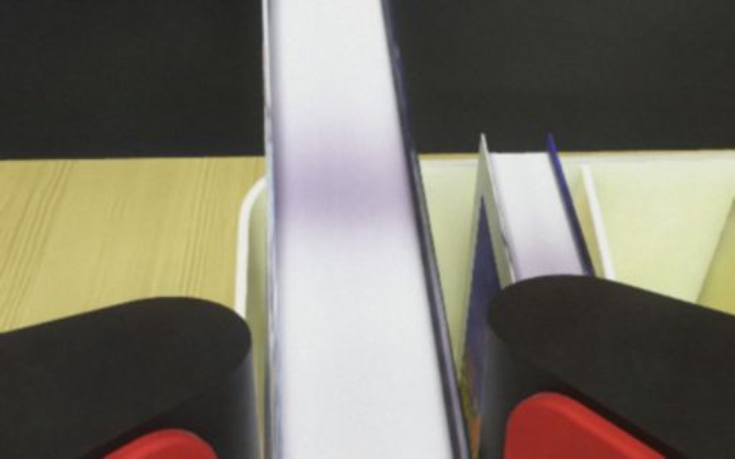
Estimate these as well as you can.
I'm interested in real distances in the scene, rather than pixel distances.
If I drew a straight line from the point at [592, 334] to the point at [373, 280], how long would it be?
Answer: around 49 mm
Measured from the camera, is the point at [592, 334] farther than the point at [73, 256]? Yes or no?
Answer: no
Find the distance between the point at [73, 256] and the point at [498, 360].
Answer: around 603 mm
